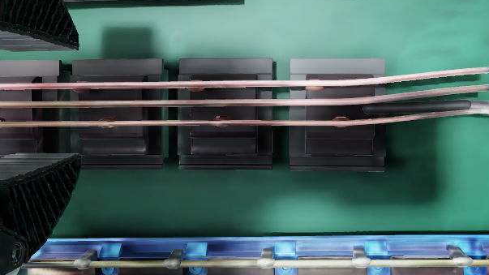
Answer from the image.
If the end effector should aim straight at the rail at x=114, y=125, what in-plane move is needed? Roughly is fine. Move 1 cm right and 1 cm down to align with the rail at x=114, y=125.
Quick check: fingertips to the rail at x=114, y=125, along the approach axis, how far? Roughly is fine. 4 cm ahead.
Which way, and how far, should the hand shift sideways to be centered on the surface at x=281, y=211? Roughly is fine. Estimate: 8 cm right.
